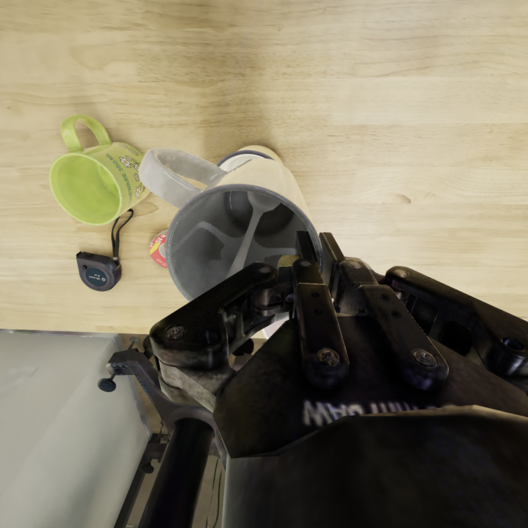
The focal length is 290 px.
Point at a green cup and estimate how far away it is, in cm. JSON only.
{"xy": [109, 186], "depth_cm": 41.7}
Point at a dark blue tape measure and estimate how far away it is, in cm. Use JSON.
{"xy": [91, 266], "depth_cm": 45.9}
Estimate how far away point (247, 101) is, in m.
0.358
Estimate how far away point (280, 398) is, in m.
0.070
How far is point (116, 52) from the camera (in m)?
0.341
